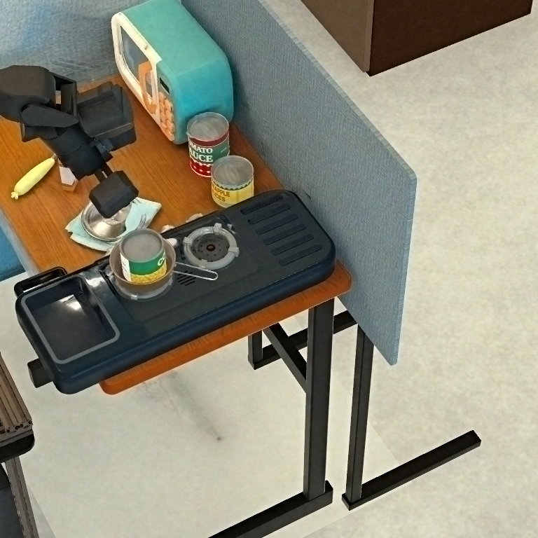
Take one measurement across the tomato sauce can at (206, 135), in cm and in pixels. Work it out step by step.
Real size: about 10.4 cm
Edges: (206, 112), (208, 177)
Apparent size = sqrt((208 - 206)^2 + (177 - 112)^2) = 65 px
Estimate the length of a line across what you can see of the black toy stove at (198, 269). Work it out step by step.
Real size: about 47.2 cm
Edges: (31, 344), (315, 217)
Apparent size = sqrt((315 - 31)^2 + (344 - 217)^2) = 311 px
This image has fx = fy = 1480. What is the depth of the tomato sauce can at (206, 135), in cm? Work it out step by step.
Depth = focal length * real size / apparent size = 1480 * 10.4 / 65 = 236.8 cm
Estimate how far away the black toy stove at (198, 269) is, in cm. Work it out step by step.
Depth = focal length * real size / apparent size = 1480 * 47.2 / 311 = 224.6 cm
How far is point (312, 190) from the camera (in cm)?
227.5
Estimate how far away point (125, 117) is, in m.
1.993
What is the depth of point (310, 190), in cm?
228.3
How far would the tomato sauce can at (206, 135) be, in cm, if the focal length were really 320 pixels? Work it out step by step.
Depth = focal length * real size / apparent size = 320 * 10.4 / 65 = 51.2 cm
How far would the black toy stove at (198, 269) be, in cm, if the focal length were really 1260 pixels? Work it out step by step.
Depth = focal length * real size / apparent size = 1260 * 47.2 / 311 = 191.2 cm
